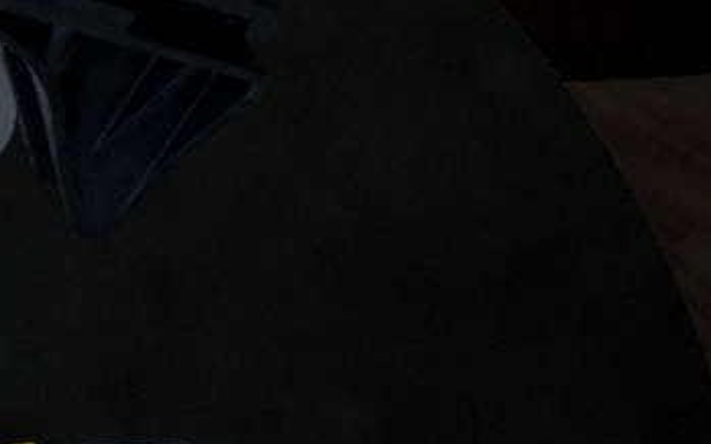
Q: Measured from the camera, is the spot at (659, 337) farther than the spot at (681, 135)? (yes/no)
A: No.
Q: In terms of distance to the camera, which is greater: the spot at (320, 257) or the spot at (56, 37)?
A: The spot at (320, 257).
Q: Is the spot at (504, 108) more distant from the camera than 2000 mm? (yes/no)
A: No.
